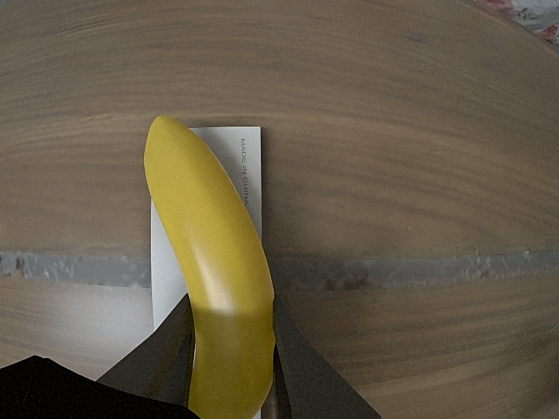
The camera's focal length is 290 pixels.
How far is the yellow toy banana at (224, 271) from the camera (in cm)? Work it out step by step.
Physical span ≈ 3.3 cm
Edges: (184, 279), (267, 263)
Span in the image = √((267 − 184)² + (279 − 263)²) = 85 px
Depth = focal length × physical span / span in the image = 290 × 3.3 / 85 = 11.3 cm
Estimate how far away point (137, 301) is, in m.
0.16
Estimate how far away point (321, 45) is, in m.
0.17
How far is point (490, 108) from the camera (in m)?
0.17
